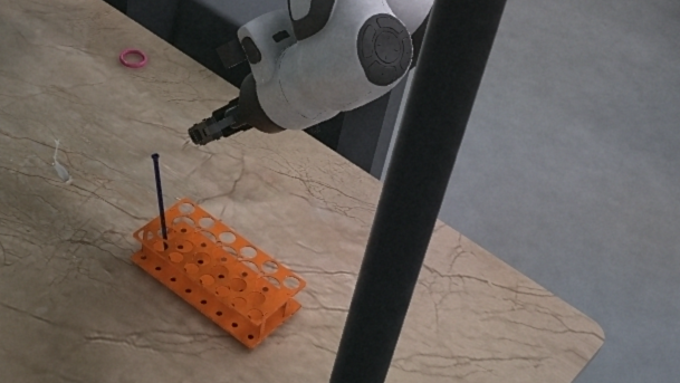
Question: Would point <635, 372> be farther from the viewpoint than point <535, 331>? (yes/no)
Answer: Yes

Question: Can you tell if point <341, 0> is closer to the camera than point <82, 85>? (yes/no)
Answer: Yes

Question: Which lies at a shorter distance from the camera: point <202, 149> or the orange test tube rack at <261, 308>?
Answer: the orange test tube rack at <261, 308>

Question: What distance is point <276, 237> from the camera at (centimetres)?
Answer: The camera is 166 centimeters from point <276, 237>.

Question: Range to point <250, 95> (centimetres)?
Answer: 135 centimeters or so.

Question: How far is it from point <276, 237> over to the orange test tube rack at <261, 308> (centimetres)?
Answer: approx 18 centimeters

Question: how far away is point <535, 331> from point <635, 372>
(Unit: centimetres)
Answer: 108 centimeters or so.

